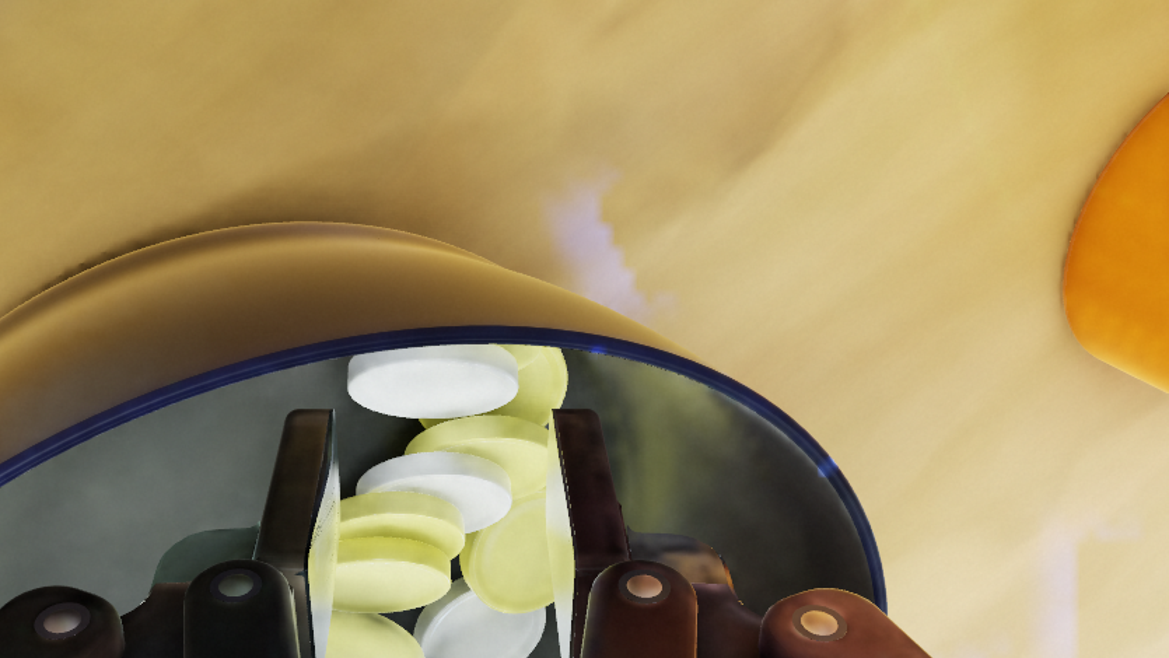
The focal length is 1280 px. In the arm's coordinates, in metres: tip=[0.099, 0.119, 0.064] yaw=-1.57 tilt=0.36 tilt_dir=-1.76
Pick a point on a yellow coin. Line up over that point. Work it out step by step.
Yellow coin: at (423, 583)
Spot straight below the gripper: (407, 397)
Offset right in the picture ≈ 0.002 m
Offset up in the picture ≈ -0.038 m
Picture right, in the arm's axes = (cos(yaw), sin(yaw)) = (cos(-1.57), sin(-1.57)) = (0.001, -1.000)
Picture up, in the arm's axes = (-sin(yaw), cos(yaw)) = (1.000, 0.001)
Move = offset right × picture right + offset up × picture up = 0.002 × (0.001, -1.000) + (-0.038) × (1.000, 0.001) = (-0.038, -0.002) m
Goal = tip + move = (0.099, 0.119) + (-0.038, -0.002) = (0.061, 0.117) m
Distance to move = √((-0.038)² + (-0.002)²) = 0.038 m
Lined up to begin with (within 0.02 m)? 0.038 ≥ 0.02, so no
